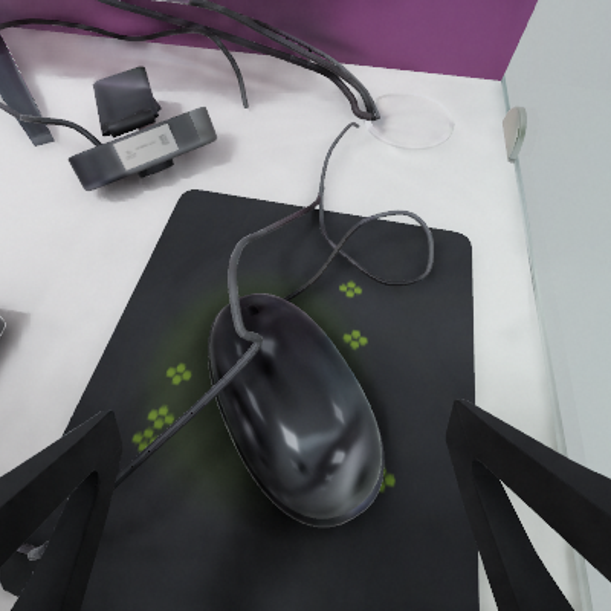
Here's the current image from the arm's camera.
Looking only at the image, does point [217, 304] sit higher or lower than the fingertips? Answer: Higher
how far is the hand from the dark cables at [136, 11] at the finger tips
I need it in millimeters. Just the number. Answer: 354
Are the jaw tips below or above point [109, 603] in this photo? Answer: Above
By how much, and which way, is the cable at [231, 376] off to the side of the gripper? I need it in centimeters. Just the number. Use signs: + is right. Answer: -2
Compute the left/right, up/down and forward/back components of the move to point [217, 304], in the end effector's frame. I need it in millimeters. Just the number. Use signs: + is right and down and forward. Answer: (-33, 26, 114)
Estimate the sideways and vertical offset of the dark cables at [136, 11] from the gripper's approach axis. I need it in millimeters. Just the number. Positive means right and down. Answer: (-109, -127)
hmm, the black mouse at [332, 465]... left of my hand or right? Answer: right
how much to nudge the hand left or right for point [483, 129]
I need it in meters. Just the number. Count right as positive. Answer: 0.15
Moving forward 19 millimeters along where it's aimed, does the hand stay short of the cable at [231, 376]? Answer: Yep
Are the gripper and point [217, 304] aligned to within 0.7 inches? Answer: Nope
